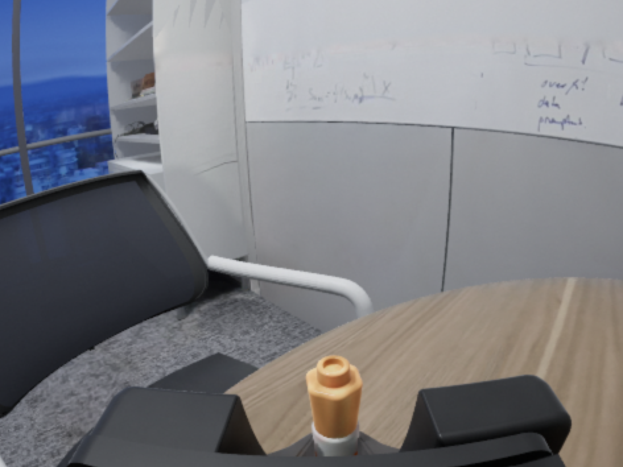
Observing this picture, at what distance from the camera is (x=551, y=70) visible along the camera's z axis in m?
0.707

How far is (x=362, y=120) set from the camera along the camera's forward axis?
1.184 meters

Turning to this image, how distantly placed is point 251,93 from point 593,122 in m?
1.348

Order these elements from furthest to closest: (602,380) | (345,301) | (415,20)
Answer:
1. (345,301)
2. (415,20)
3. (602,380)

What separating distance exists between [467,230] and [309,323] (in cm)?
93.5

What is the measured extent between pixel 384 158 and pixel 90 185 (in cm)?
85.5

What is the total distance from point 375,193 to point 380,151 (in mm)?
142

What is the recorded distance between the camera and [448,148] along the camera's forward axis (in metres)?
0.983

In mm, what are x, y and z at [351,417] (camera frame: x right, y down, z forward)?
(13, 62, 118)

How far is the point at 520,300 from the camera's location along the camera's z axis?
43.2cm

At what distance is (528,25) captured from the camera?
2.327ft

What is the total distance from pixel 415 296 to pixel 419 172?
40.9 cm

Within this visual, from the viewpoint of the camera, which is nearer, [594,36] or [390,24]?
[594,36]

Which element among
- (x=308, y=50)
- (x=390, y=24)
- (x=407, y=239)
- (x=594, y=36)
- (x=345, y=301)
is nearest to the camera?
(x=594, y=36)

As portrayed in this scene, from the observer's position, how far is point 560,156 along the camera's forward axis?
2.467 feet

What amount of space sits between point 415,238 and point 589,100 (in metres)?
0.655

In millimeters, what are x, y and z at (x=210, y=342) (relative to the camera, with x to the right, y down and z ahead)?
(-445, 477, 1587)

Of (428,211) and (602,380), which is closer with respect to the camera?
(602,380)

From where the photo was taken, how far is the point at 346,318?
149.9cm

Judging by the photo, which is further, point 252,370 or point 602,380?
point 252,370

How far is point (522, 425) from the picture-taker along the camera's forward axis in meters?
0.038

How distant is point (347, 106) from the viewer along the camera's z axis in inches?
47.73

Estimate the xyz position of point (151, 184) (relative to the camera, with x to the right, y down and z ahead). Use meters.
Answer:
(-0.301, -0.092, 0.666)
